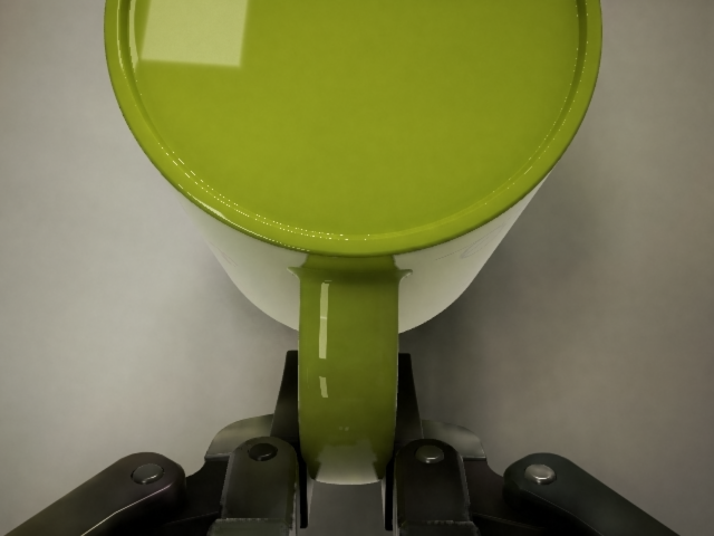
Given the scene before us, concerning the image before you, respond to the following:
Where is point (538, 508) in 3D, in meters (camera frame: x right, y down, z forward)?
(0.029, 0.038, 0.121)

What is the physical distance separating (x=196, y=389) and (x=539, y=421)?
104 millimetres

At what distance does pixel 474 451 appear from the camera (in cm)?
14.3

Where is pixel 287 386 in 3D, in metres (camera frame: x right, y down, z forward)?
(-0.015, 0.025, 0.158)

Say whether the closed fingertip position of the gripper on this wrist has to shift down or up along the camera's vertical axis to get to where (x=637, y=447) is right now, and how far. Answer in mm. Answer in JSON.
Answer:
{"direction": "down", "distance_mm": 24}

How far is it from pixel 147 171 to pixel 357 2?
0.130 metres

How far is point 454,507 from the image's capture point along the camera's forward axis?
119 millimetres

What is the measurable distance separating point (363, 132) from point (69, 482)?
0.160 metres

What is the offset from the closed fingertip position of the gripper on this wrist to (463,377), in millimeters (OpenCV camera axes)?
(34, 4, 50)

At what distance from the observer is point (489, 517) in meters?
0.126

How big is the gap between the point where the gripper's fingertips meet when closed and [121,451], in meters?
0.088

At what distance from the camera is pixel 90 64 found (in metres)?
0.244

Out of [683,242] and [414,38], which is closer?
[414,38]

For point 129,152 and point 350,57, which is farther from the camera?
point 129,152

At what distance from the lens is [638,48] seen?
0.242 m

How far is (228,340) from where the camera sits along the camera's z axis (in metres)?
0.231

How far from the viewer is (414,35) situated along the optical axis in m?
0.127

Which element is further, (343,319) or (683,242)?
(683,242)

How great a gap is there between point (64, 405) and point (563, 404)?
0.496ft

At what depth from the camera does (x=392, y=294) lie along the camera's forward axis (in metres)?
0.130

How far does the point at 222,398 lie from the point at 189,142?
0.123 meters

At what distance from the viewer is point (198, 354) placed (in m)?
0.230

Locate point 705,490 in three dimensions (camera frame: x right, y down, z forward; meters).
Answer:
(0.103, 0.066, 0.223)

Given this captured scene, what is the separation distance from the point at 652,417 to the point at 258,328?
12.2 cm

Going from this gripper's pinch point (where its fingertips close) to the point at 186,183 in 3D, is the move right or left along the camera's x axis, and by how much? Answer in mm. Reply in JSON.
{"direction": "left", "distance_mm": 25}
